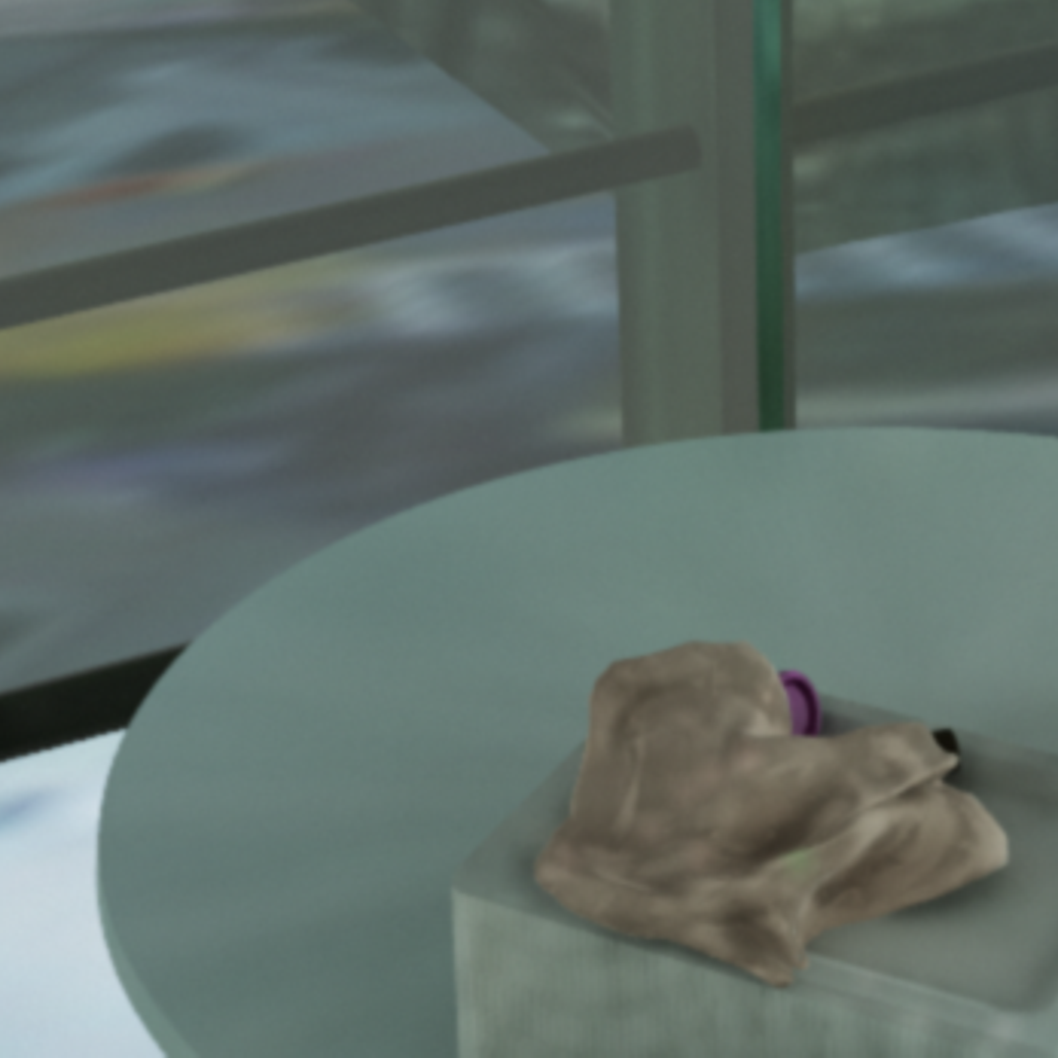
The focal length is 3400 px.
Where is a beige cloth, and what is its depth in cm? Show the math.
Pixel: (733, 806)
Endpoints: (585, 752), (963, 885)
Size in the image = √((963 − 585)² + (885 − 752)²) = 401 px
Physical size ≈ 20.7 cm
Distance from the camera = focal length × physical size / size in the image = 3400 × 20.7 / 401 = 175.5 cm
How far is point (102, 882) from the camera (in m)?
2.102
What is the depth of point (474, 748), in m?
2.217
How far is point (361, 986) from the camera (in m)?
1.983
